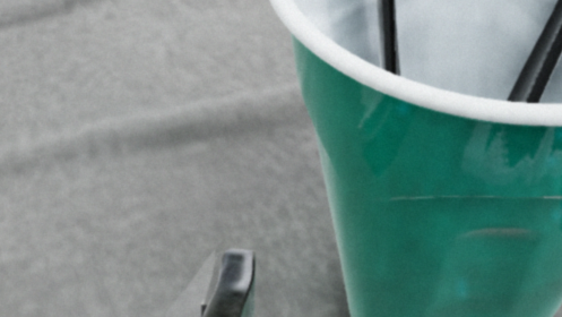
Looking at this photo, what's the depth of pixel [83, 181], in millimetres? 266 millimetres
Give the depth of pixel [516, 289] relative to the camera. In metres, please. 0.166 metres
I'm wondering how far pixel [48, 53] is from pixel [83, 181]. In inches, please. 3.2 inches
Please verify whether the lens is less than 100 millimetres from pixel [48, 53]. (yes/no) No
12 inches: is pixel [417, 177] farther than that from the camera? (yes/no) No
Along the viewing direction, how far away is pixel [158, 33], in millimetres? 327 millimetres
